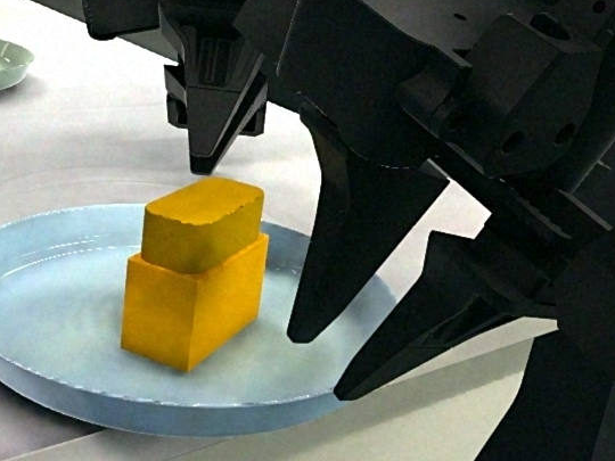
the surface at (502, 67) depth estimate (inches):
7.3
the surface at (591, 72) distance from lens (inches):
7.4
the surface at (510, 412) depth (from camera) (inches):
31.7
range to the yellow block at (220, 253) (inches):
13.2
distance the yellow block at (220, 253) to the surface at (79, 222) (inches):
4.7
camera depth of the surface at (79, 222) (inches):
16.8
camera range to the surface at (498, 151) (inches):
7.4
